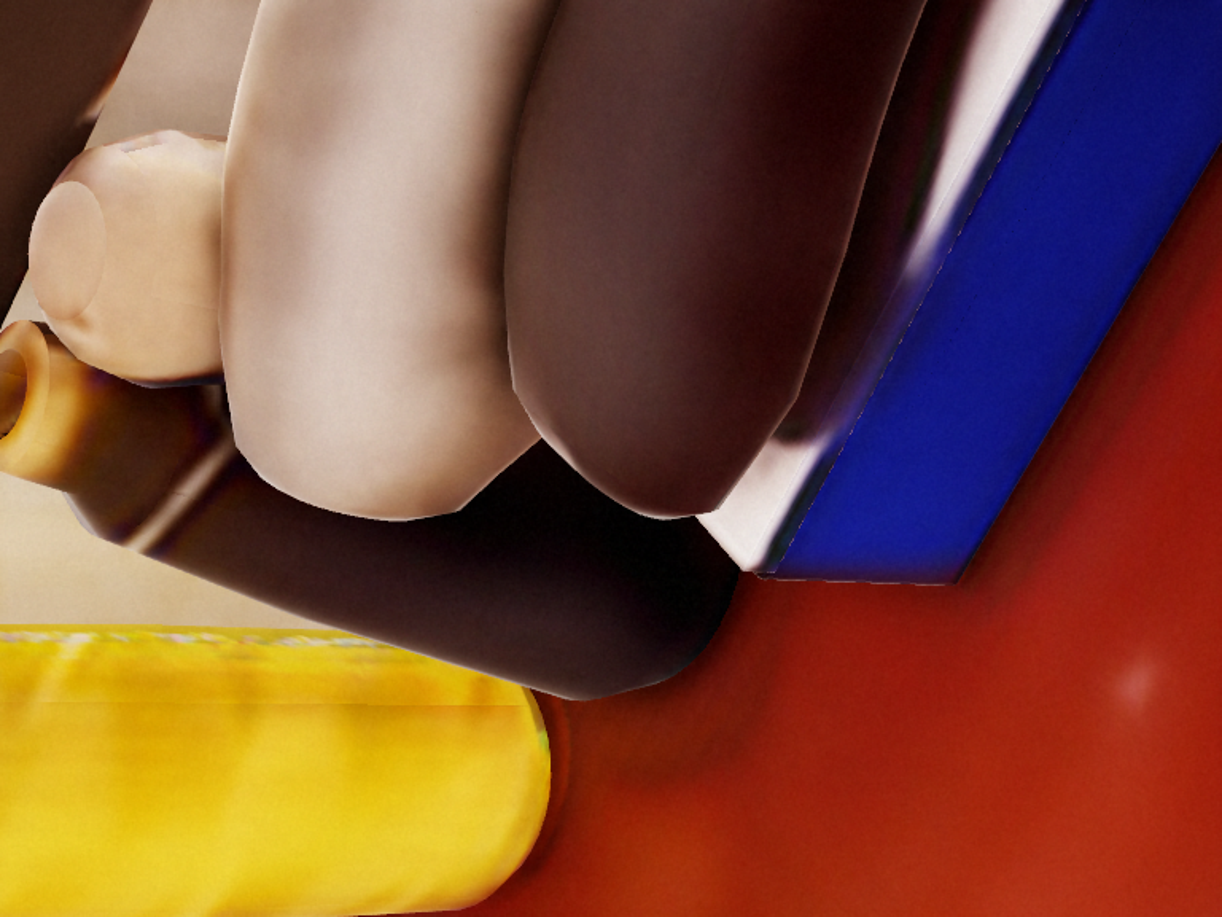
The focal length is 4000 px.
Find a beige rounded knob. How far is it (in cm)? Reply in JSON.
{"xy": [151, 279], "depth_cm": 50.5}
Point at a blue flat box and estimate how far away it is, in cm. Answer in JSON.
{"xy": [1152, 148], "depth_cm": 49.8}
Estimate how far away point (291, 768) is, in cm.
56.3
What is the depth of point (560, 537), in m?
0.548
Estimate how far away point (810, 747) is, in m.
0.557
